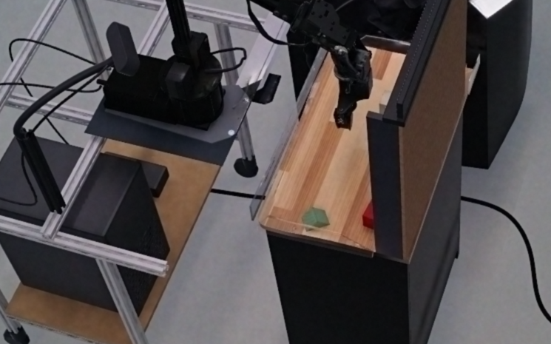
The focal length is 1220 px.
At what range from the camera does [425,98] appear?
5.641ft

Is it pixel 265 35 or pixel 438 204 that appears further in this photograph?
pixel 438 204

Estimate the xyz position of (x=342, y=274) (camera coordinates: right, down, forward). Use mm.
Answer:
(110, 168, 2007)

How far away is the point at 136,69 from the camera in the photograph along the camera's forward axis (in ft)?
5.565

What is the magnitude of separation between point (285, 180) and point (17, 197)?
478mm

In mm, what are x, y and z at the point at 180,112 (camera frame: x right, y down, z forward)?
(-157, -98, 2025)

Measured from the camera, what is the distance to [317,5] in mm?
1764

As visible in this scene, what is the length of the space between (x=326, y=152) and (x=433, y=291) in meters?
0.402

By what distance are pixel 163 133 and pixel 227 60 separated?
33.1cm

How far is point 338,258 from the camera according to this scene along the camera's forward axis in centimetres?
196.7

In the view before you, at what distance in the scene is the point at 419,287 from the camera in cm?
208.9

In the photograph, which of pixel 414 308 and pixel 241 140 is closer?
pixel 414 308

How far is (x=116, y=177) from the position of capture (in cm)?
212.1

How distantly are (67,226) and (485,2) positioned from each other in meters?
0.853

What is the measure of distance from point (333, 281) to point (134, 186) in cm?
38.7

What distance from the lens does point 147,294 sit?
2314 mm

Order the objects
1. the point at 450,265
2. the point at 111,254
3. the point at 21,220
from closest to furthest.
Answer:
the point at 111,254
the point at 21,220
the point at 450,265

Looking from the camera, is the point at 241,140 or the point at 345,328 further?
the point at 241,140

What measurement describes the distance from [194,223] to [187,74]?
1.769ft

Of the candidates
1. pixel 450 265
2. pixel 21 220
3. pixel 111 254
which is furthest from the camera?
pixel 450 265

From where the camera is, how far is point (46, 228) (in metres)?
1.987

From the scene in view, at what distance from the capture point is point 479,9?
2.226m

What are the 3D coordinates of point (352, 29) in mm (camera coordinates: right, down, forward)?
(111, -205, 1768)
